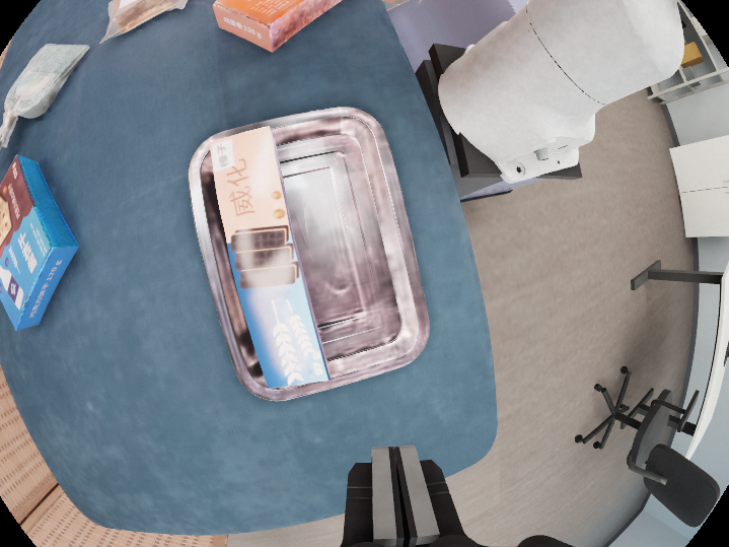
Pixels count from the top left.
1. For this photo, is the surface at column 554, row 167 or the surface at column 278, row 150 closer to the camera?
The surface at column 278, row 150 is in front.
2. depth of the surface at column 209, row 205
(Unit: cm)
22.6 cm.
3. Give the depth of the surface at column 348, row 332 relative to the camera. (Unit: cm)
I'd say 26.7 cm.
